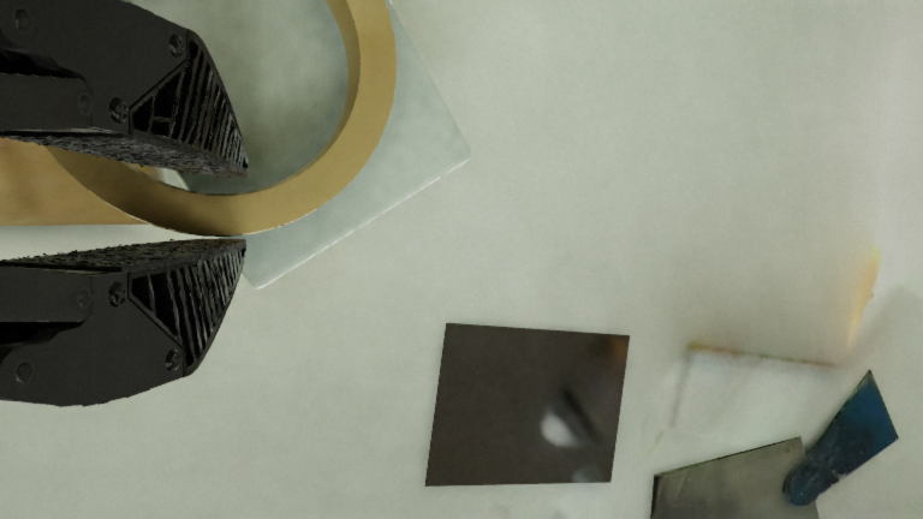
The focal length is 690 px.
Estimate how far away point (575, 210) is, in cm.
36.9
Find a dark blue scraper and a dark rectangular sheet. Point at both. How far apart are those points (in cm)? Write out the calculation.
Dark blue scraper: at (844, 451), depth ≈ 44.5 cm
Dark rectangular sheet: at (516, 375), depth ≈ 36.0 cm
Difference in the image plane ≈ 22.7 cm
Depth difference = 44.5 − 36.0 = 8.5 cm
Straight-line distance = √(difference in the image plane² + depth difference²) = √(22.7² + 8.5²) = 24.2 cm
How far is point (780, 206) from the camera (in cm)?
42.0
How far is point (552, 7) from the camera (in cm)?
35.9
